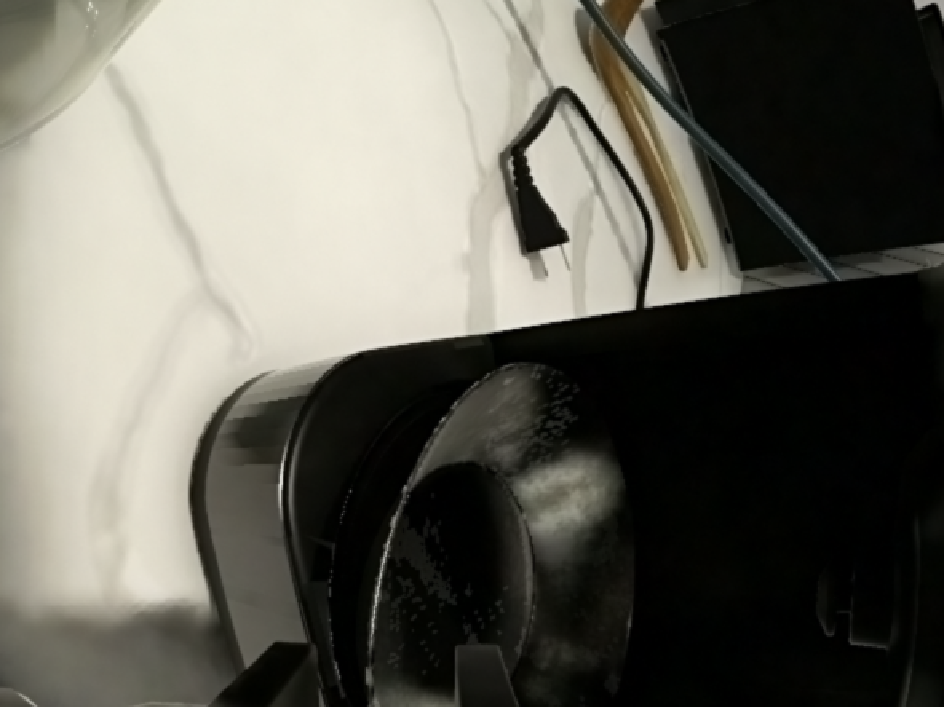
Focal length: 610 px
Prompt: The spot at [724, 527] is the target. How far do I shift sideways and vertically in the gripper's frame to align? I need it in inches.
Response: right by 4.1; up by 0.7

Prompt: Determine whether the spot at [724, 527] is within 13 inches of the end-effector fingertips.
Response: yes

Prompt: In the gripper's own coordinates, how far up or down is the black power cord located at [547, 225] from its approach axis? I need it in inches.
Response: up by 6.2

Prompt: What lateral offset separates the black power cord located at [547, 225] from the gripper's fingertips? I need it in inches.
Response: right by 2.5

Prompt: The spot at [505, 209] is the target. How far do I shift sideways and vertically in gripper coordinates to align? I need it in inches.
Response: right by 1.7; up by 6.6

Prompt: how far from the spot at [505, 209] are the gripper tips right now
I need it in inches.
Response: 10.0

